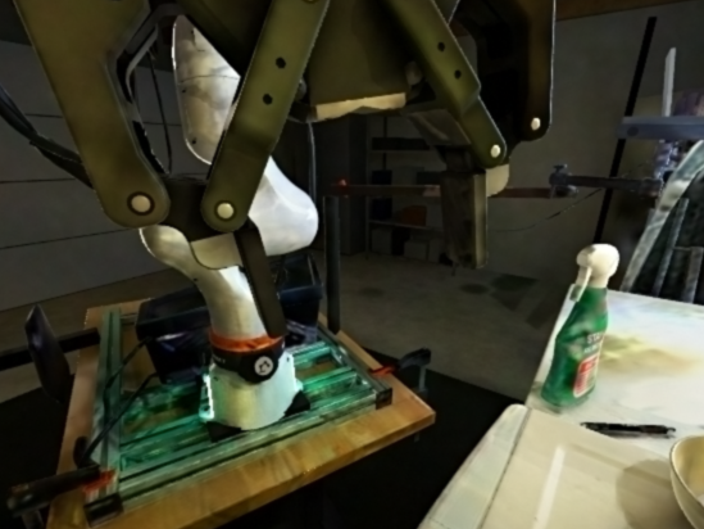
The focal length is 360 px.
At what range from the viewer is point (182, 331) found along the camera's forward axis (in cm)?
71.6

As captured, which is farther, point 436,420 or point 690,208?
point 436,420

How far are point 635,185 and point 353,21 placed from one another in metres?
0.808

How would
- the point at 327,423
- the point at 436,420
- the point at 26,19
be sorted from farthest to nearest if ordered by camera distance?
the point at 436,420
the point at 327,423
the point at 26,19

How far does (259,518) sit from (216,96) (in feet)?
4.908

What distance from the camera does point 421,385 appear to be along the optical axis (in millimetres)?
834

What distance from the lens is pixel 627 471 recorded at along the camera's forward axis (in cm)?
35.4

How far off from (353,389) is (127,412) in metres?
0.426

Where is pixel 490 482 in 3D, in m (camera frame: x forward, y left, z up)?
(0.345, -0.139, -0.218)

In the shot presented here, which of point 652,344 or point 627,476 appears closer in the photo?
point 627,476

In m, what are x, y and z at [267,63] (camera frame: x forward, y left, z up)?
(0.090, 0.020, 0.048)

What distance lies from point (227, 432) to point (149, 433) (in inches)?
5.22

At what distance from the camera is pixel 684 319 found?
861 mm

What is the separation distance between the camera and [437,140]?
0.135 m

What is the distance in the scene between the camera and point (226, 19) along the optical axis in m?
0.091

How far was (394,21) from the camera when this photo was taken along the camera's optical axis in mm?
100

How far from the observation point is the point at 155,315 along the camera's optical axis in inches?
29.04

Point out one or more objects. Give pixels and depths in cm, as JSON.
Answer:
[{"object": "green spray bottle", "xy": [581, 378], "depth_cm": 55.5}]
